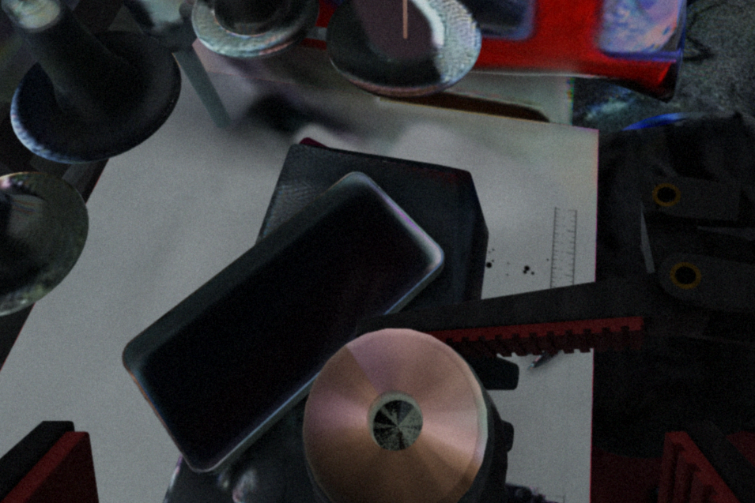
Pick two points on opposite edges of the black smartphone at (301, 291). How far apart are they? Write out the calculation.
Physical span ≈ 16.2 cm
Endpoints: (159, 421), (398, 205)
Span in pixels = √((398 - 159)² + (421 - 205)²) = 322 px
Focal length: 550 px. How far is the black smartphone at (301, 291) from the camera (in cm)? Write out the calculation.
Distance from the camera = focal length · physical span / span in pixels = 550 · 16.2 / 322 = 27.7 cm
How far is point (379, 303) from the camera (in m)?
0.289
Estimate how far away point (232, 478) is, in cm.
26.3
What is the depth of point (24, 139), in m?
0.426
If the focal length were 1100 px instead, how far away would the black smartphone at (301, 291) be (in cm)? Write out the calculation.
Distance from the camera = focal length · physical span / span in pixels = 1100 · 16.2 / 322 = 55.3 cm
